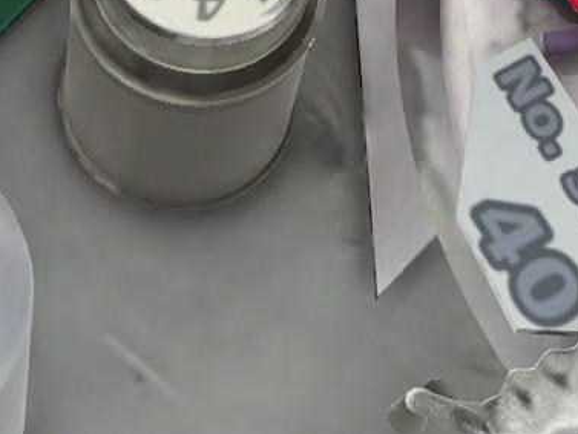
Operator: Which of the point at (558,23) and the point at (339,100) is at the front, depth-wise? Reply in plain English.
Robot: Weighing the point at (558,23) against the point at (339,100) for camera distance, the nearer is the point at (558,23).
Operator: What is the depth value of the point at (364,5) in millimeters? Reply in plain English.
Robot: In camera coordinates, the point at (364,5) has a depth of 759 mm.
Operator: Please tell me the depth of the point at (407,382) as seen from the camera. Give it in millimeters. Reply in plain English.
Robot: Measured from the camera, the point at (407,382) is 735 mm away.
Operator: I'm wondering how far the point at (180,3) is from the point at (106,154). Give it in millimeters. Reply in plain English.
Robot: Straight-line distance, the point at (106,154) to the point at (180,3): 74 mm.
